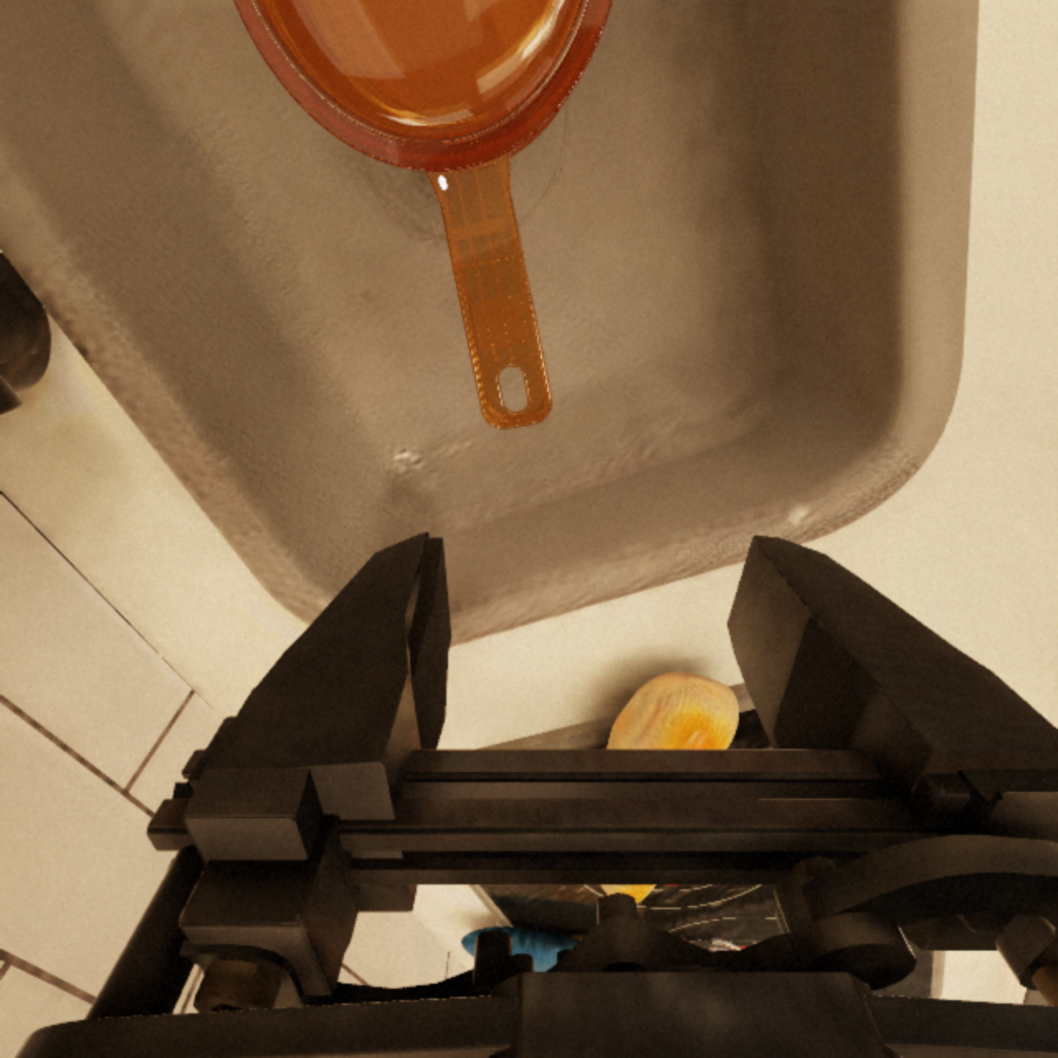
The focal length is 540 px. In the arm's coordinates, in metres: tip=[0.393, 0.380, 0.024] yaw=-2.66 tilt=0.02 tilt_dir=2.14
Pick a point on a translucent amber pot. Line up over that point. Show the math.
Translucent amber pot: at (490, 329)
Where the gripper would land: (560, 404)
Error right in the image ≈ -0.022 m
Error up in the image ≈ 0.029 m
Image right, in the arm's axes = (cos(yaw), sin(yaw)) = (cos(-2.66), sin(-2.66)) = (-0.886, -0.463)
Image up, in the arm's axes = (-sin(yaw), cos(yaw)) = (0.463, -0.886)
Move = error right × image right + error up × image up = -0.022 × (-0.886, -0.463) + 0.029 × (0.463, -0.886) = (0.033, -0.016) m
New position = tip + move = (0.393, 0.380) + (0.033, -0.016) = (0.426, 0.364) m
Distance to move = √(0.033² + (-0.016)²) = 0.037 m
Lined up already (within 0.02 m)? 0.037 ≥ 0.02, so no
